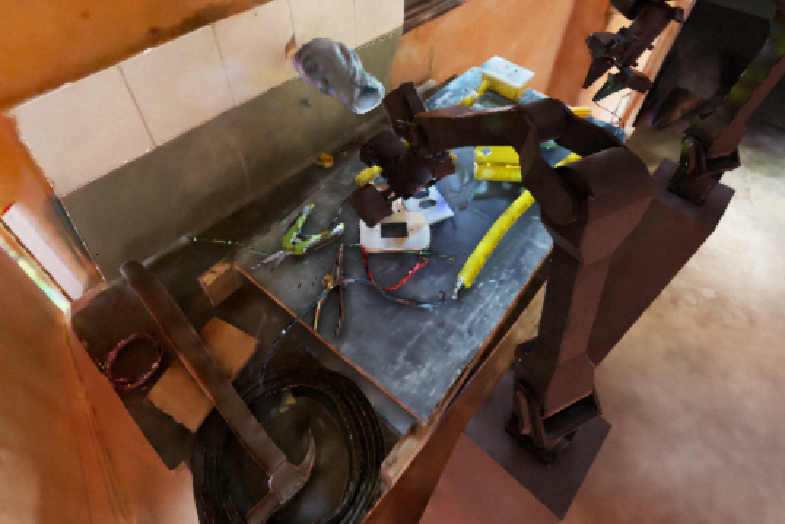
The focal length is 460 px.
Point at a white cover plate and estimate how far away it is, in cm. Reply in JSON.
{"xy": [419, 237], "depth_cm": 78.5}
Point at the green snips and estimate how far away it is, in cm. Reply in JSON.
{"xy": [289, 235], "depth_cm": 78.0}
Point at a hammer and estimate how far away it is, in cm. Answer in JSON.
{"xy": [202, 359], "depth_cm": 67.8}
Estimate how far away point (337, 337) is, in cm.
66.8
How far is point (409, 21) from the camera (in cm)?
113.9
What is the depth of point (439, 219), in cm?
82.0
